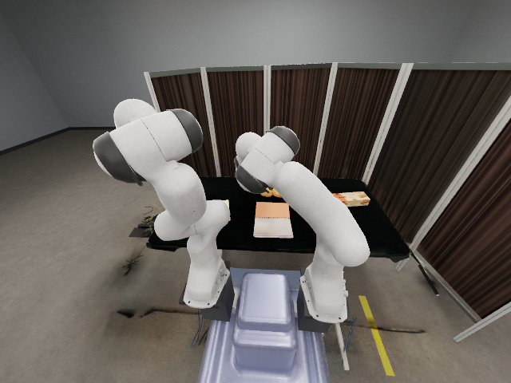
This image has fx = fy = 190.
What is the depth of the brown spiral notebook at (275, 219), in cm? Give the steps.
Actual span ≈ 21.0 cm
Opposite edges: (254, 219), (289, 220)
Apparent span = √((289 − 254)² + (220 − 219)²) = 35 px
Depth = focal length × actual span ÷ apparent span = 190 × 21.0 ÷ 35 = 114.0 cm
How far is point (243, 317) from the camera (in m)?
0.702
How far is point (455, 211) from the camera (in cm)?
115.4
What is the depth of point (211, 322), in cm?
102.4
